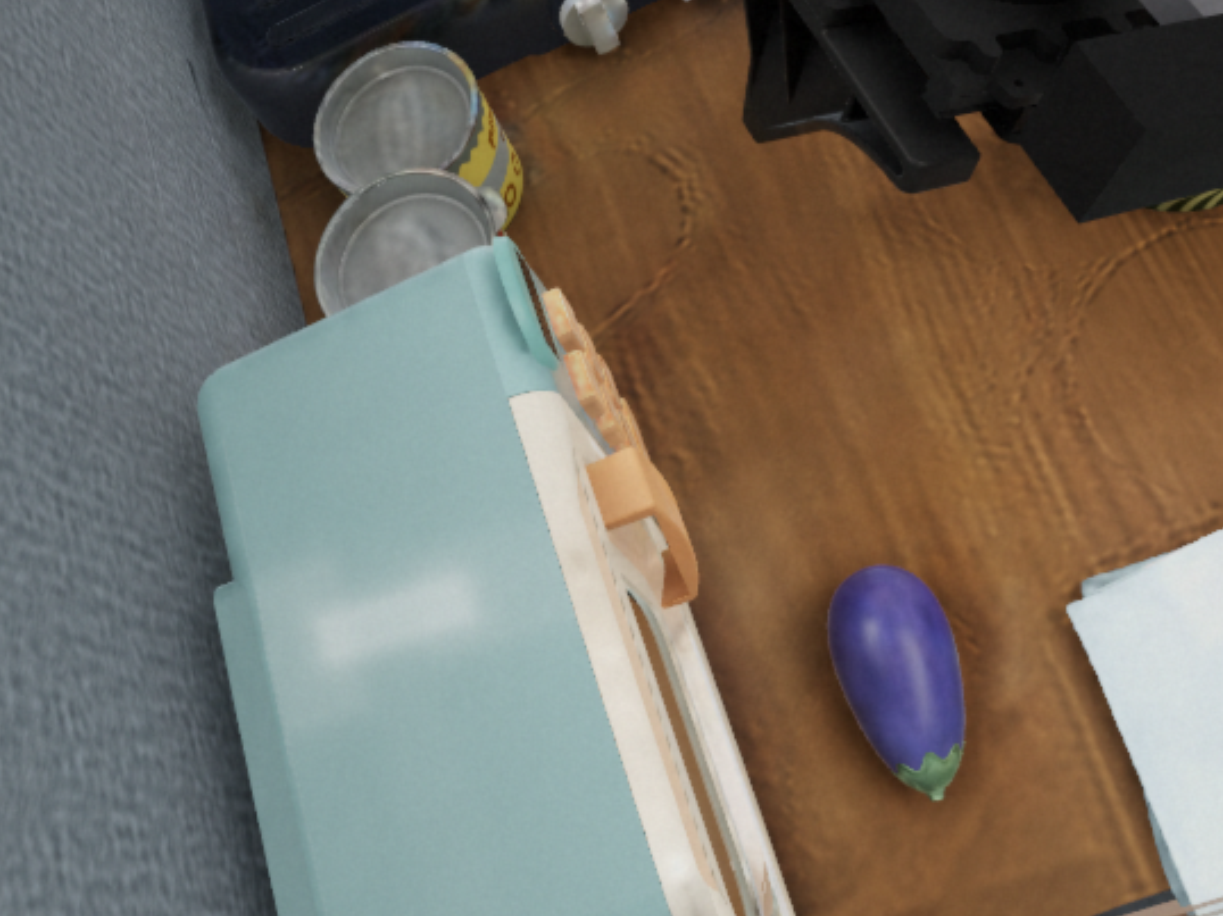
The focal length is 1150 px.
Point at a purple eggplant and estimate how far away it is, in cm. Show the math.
Pixel: (892, 685)
Endpoints: (865, 568), (942, 800)
Size in pixels = √((942 − 865)² + (800 − 568)²) = 244 px
Actual size ≈ 7.6 cm
Distance = focal length × actual size / size in pixels = 1150 × 7.6 / 244 = 35.8 cm
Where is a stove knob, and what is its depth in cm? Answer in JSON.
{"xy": [596, 21], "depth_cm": 46.6}
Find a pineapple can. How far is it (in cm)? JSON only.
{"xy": [376, 67], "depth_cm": 45.2}
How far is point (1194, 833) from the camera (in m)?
0.345
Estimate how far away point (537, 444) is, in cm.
28.8
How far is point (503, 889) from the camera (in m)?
0.263
